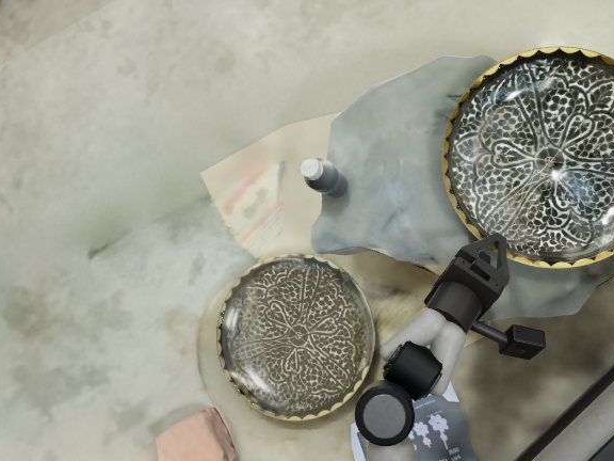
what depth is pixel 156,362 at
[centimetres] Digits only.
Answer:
122.7
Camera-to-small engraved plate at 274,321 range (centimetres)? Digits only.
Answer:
116.2
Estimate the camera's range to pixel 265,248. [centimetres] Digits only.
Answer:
120.3
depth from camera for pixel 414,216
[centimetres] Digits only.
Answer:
89.8
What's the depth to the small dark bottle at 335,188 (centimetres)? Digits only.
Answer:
90.6
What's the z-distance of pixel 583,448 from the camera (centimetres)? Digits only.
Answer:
82.2
